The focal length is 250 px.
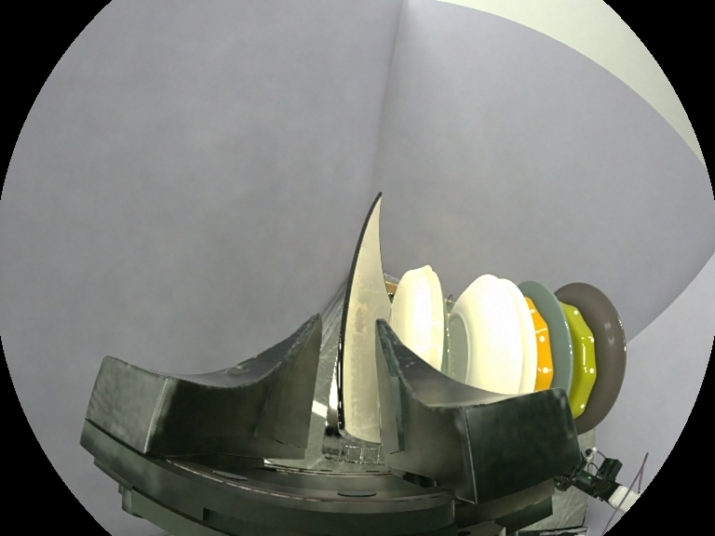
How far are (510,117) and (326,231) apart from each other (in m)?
0.509

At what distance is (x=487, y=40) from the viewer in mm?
325

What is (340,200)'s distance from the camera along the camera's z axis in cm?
55.4

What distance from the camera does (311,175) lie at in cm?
39.0

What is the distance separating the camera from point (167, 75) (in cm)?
10.8

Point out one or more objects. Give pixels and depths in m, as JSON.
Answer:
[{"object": "muted teal plate", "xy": [542, 302], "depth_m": 0.228}, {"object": "dark grey plate", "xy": [608, 359], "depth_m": 0.171}, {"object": "silver dish rack", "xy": [331, 450], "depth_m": 0.205}]

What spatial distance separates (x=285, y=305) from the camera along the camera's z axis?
503mm

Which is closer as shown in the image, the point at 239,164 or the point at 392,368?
the point at 392,368

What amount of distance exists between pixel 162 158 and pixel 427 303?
0.809 feet

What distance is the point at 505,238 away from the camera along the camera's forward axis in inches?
24.96

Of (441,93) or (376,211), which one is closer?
(376,211)

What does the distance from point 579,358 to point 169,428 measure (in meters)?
0.356

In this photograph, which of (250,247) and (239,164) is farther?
(250,247)

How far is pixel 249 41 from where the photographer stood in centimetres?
15.2

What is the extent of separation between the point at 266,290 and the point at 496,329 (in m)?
0.350

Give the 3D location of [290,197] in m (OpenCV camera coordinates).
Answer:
(-0.102, -0.107, 0.361)

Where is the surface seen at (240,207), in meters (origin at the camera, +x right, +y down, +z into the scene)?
(-0.138, -0.072, 0.268)

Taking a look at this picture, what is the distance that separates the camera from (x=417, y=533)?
0.016 metres
